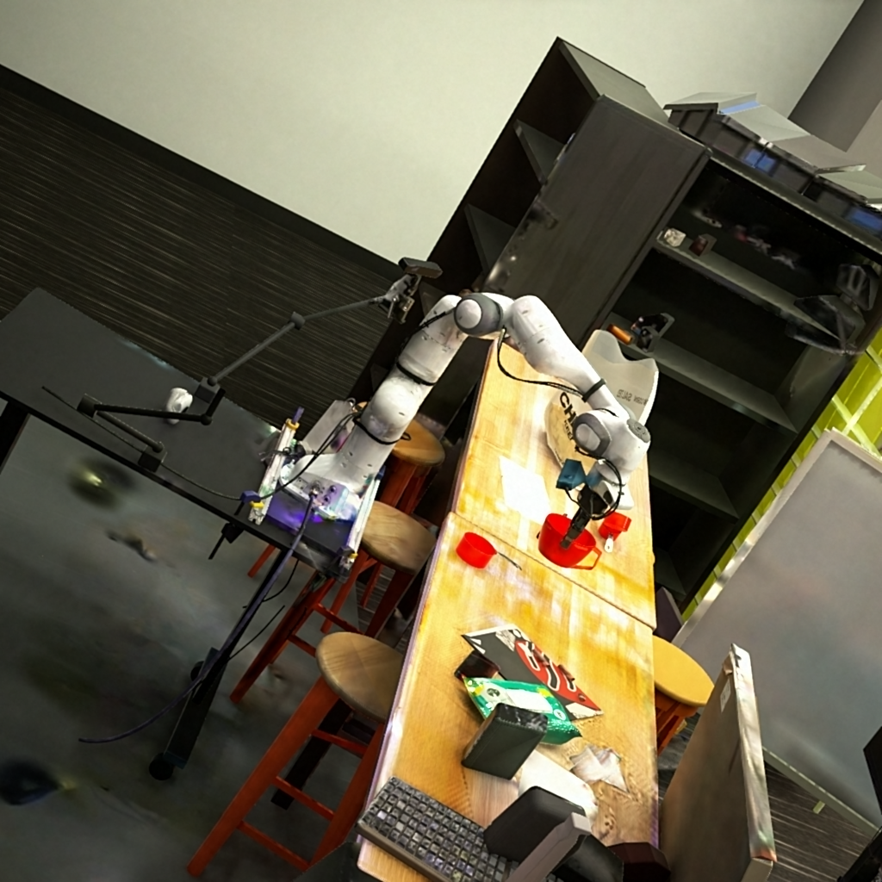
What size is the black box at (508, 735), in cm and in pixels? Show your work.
Physical span ≈ 14.8 cm
Edge pixels: (482, 772), (528, 709)
Span in the image = √((528 - 482)² + (772 - 709)²) = 78 px
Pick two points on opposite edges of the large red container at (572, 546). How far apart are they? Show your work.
Physical span ≈ 15.5 cm
Edge pixels: (540, 530), (598, 559)
Span in the image = √((598 - 540)² + (559 - 530)²) = 65 px
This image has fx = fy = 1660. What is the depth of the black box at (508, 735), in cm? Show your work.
Distance from the camera = focal length · physical span / span in the image = 1660 · 14.8 / 78 = 315.0 cm
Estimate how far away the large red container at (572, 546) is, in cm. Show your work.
Distance from the camera = focal length · physical span / span in the image = 1660 · 15.5 / 65 = 395.8 cm
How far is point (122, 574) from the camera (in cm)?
501.8
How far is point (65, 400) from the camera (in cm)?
393.2
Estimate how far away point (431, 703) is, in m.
3.306
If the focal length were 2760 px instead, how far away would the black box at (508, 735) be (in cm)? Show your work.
Distance from the camera = focal length · physical span / span in the image = 2760 · 14.8 / 78 = 523.7 cm
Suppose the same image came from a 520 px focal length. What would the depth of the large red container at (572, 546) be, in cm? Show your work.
Distance from the camera = focal length · physical span / span in the image = 520 · 15.5 / 65 = 124.0 cm
